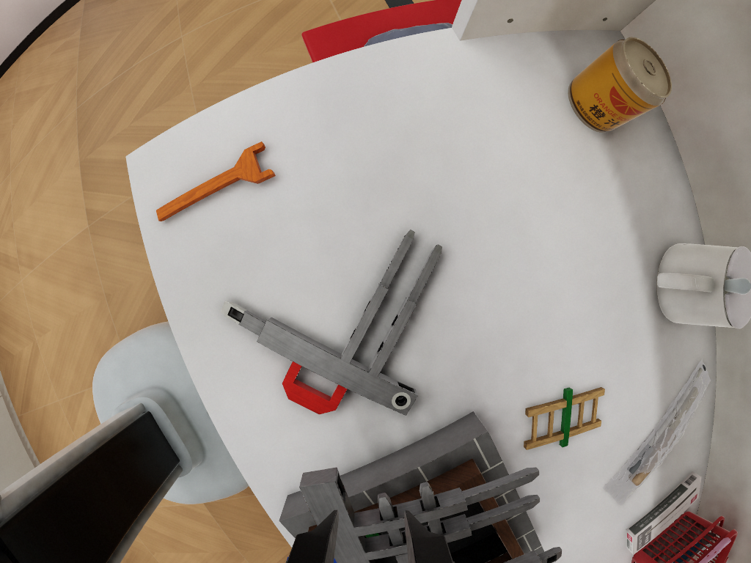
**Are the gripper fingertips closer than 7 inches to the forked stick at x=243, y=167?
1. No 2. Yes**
1

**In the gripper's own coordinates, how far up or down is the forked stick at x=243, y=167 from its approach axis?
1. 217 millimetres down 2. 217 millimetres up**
2

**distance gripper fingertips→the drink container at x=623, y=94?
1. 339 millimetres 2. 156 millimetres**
1

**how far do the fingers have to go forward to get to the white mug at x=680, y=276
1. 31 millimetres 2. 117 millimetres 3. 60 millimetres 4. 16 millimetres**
3

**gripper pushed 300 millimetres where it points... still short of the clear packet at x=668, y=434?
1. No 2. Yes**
1

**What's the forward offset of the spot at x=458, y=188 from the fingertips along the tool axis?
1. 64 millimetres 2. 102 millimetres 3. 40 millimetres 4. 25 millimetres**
2

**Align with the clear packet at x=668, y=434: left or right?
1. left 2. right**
2

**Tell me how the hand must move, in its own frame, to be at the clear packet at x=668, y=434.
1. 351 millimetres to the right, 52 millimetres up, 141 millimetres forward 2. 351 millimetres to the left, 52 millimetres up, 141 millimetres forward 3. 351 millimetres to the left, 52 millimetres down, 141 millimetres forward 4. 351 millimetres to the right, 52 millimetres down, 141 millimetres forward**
4

